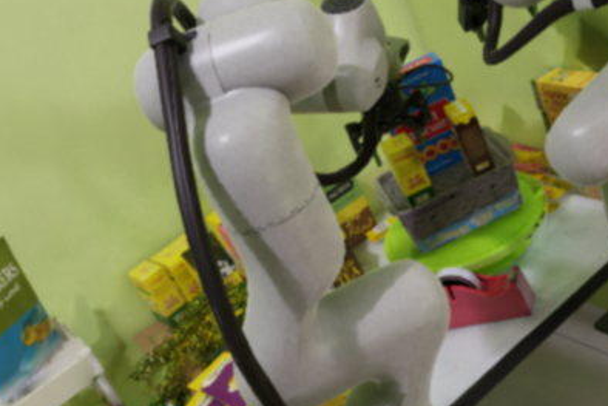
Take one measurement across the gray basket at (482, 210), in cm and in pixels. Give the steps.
Real span ≈ 21.5 cm
Edge pixels: (409, 236), (518, 185)
Apparent span = √((518 − 409)² + (236 − 185)²) = 120 px
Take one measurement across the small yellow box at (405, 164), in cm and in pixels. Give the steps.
Real span ≈ 12.6 cm
Edge pixels: (393, 136), (422, 201)
Apparent span = √((422 − 393)² + (201 − 136)²) = 71 px
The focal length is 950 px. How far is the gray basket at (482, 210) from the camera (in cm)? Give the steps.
Distance from the camera = focal length × real span ÷ apparent span = 950 × 21.5 ÷ 120 = 170.2 cm
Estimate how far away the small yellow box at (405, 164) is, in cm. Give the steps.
Distance from the camera = focal length × real span ÷ apparent span = 950 × 12.6 ÷ 71 = 168.6 cm
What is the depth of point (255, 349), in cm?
102.6
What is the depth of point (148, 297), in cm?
173.3
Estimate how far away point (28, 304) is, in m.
1.537
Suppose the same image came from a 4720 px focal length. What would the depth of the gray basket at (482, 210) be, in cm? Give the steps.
Distance from the camera = focal length × real span ÷ apparent span = 4720 × 21.5 ÷ 120 = 845.7 cm
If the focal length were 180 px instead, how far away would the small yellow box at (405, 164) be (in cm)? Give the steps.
Distance from the camera = focal length × real span ÷ apparent span = 180 × 12.6 ÷ 71 = 31.9 cm
